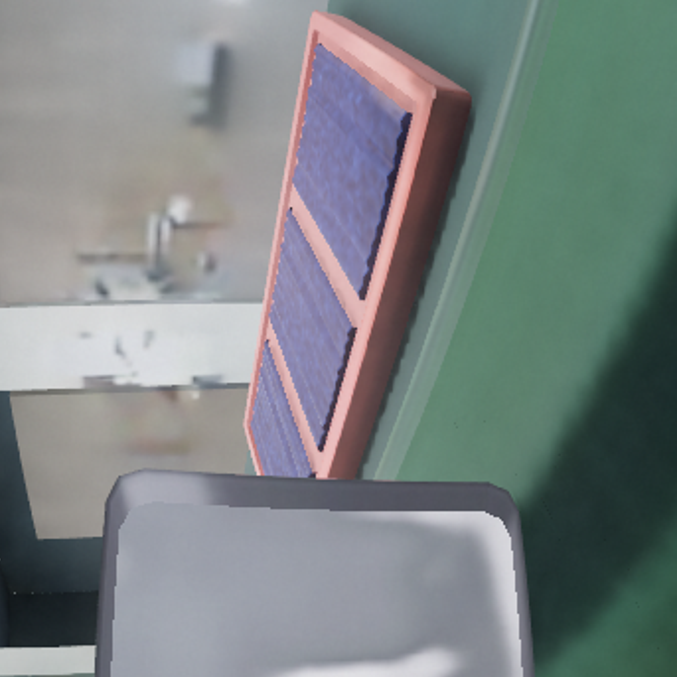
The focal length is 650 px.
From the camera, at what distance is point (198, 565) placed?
0.361ft

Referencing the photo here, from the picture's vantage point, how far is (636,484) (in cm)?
29.5

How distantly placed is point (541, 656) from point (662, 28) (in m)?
0.356

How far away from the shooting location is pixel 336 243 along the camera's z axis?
1.914ft

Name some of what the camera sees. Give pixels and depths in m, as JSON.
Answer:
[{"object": "red tray", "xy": [336, 358], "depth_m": 0.592}]

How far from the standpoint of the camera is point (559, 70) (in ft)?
1.103

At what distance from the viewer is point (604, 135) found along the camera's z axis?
0.309 m

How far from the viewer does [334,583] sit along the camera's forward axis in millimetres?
115

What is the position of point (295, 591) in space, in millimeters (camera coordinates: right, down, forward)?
(-7, 46, 112)

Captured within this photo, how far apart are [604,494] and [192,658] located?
0.273m

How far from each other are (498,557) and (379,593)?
2.7cm

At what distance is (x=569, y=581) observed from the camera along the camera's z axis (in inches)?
13.30

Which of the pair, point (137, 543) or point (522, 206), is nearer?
point (137, 543)

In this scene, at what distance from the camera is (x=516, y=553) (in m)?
0.127

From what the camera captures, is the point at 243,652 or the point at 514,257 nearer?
the point at 243,652

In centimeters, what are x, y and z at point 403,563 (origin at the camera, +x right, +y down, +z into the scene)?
(1.3, 4.4, 12.0)

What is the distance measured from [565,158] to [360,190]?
22.0 cm
